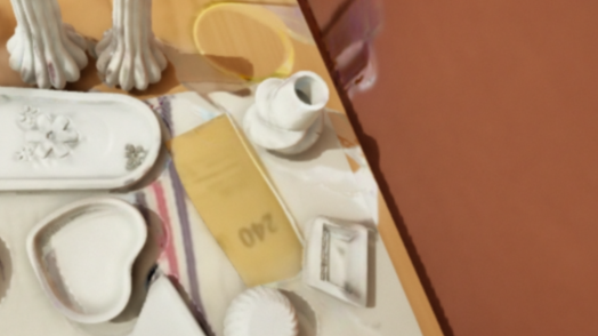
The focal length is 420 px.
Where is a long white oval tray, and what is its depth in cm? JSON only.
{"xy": [63, 157], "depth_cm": 28.0}
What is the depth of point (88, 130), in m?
0.29
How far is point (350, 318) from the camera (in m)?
0.31
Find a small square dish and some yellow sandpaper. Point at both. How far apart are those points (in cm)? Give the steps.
Small square dish: at (344, 271), depth ≈ 30.7 cm
Yellow sandpaper: at (256, 255), depth ≈ 29.9 cm
Offset across the image ≈ 6.7 cm
Depth offset = 30.7 - 29.9 = 0.8 cm
Distance = √(offset across the image² + depth offset²) = √(6.7² + 0.8²) = 6.7 cm
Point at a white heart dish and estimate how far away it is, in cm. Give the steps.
Position in the image: (90, 280)
Opposite edges: (68, 203), (122, 310)
Size in the image = √((122 - 68)² + (310 - 203)²) = 120 px
Actual size ≈ 7.4 cm
Distance = focal length × actual size / size in the image = 420 × 7.4 / 120 = 25.9 cm
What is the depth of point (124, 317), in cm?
26.4
